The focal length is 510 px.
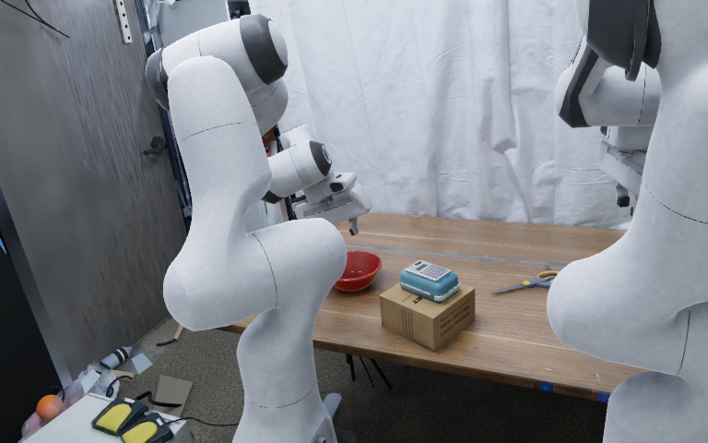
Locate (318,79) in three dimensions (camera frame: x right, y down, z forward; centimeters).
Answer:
(-11.7, -46.6, 168.4)

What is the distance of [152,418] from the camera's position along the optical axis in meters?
1.736

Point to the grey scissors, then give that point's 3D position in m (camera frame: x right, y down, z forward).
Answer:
(534, 283), at (0.444, 0.153, 1.260)

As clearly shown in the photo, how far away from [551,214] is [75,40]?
2118 millimetres

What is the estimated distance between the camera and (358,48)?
159.7 cm

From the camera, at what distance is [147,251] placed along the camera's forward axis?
2.751 metres

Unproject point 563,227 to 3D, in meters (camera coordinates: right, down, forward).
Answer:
(0.642, 0.018, 1.564)

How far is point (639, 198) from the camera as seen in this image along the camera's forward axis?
17.12 inches

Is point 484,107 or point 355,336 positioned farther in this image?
point 484,107

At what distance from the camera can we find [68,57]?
2240 millimetres

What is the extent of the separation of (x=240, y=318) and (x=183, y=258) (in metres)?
0.106

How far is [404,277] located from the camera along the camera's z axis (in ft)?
3.678

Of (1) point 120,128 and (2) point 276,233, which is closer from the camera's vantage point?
(2) point 276,233

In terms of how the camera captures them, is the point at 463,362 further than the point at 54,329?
No

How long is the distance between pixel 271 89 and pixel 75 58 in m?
1.821

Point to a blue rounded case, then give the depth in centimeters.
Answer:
(443, 286), 106.5 centimeters

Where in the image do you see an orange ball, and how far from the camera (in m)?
(50, 401), 2.081 m

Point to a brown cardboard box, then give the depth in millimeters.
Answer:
(453,318), 1084 millimeters

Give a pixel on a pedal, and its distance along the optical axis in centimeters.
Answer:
(111, 417), 174.8 centimeters

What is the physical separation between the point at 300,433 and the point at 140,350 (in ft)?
7.204

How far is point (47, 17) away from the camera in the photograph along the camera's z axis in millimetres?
2136

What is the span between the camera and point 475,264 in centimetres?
139.9
